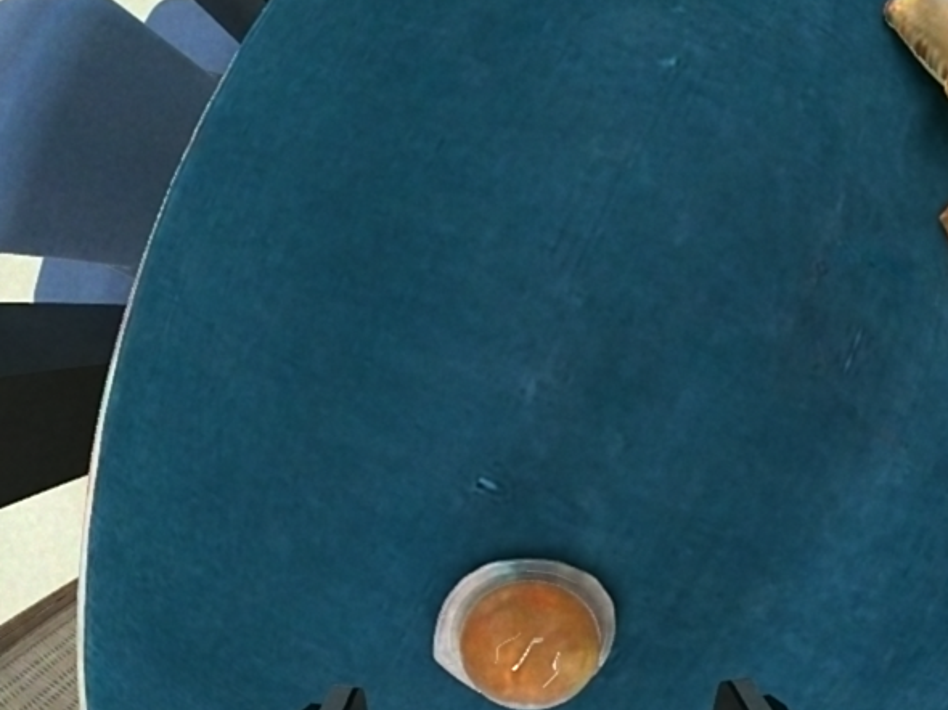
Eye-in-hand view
how far r the fingers from the point at x=177, y=540
Report lengths in centimetres.
Answer: 25 cm
The orange rounded dome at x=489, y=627 and the point at x=450, y=619, which one is more close to the robot fingers?
Answer: the orange rounded dome
How far must I push the gripper forward so the fingertips line up with the point at x=209, y=697, in centimetres?
Answer: 14 cm
what's the side-to-side gap from the fingers to the point at x=209, y=697
Report lengths in centimetres.
Answer: left by 21 cm
